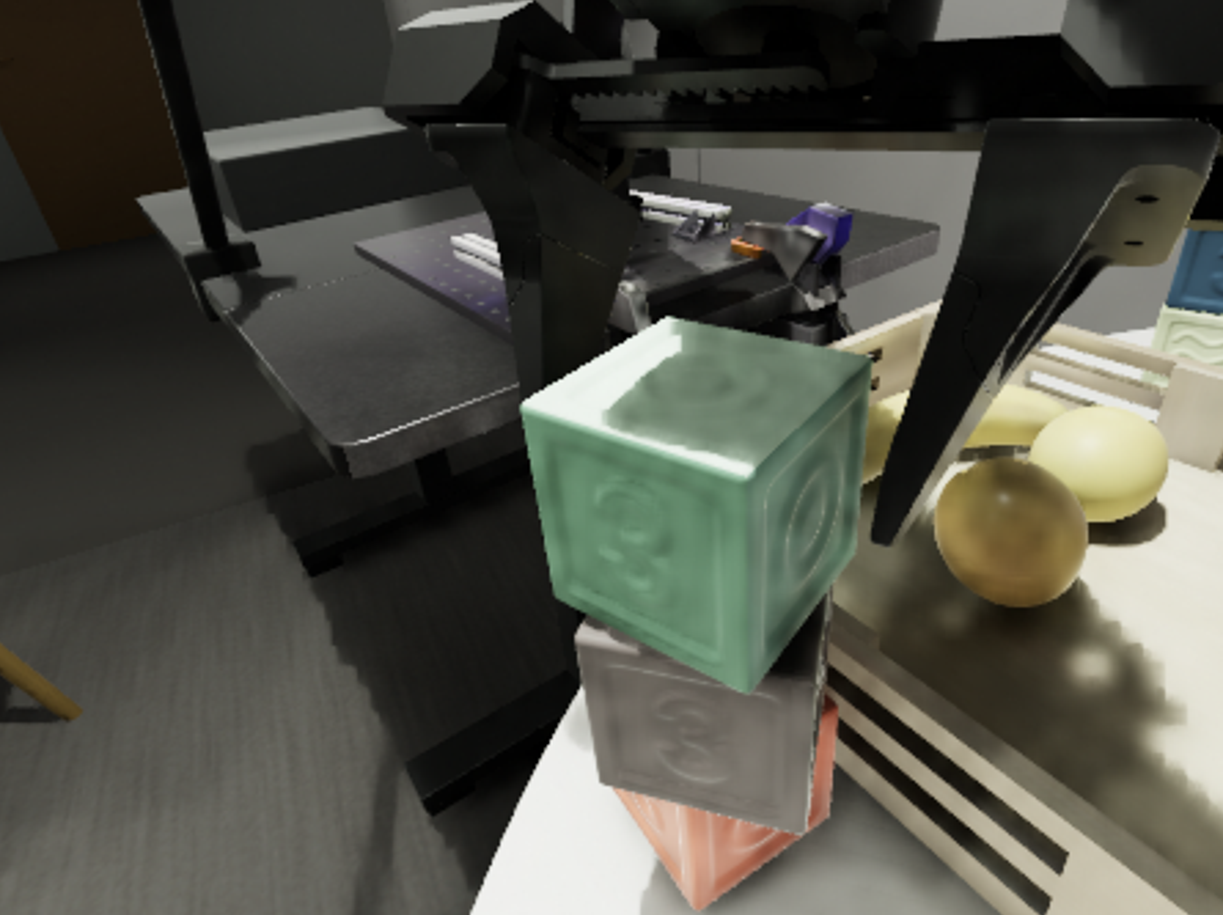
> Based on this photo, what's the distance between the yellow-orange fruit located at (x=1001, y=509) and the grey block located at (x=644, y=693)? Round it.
18 centimeters.
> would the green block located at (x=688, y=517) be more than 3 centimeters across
Yep.
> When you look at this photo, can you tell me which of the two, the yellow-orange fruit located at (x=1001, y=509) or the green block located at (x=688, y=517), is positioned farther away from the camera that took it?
The yellow-orange fruit.
